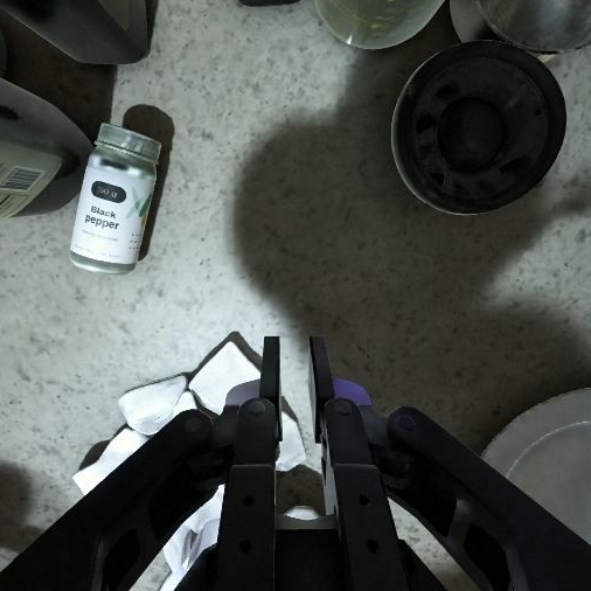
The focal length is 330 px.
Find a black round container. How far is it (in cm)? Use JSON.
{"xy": [510, 131], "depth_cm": 20.7}
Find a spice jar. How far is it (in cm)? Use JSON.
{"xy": [119, 183], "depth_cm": 22.3}
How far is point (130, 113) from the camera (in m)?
0.26
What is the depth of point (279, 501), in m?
0.30
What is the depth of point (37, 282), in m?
0.28
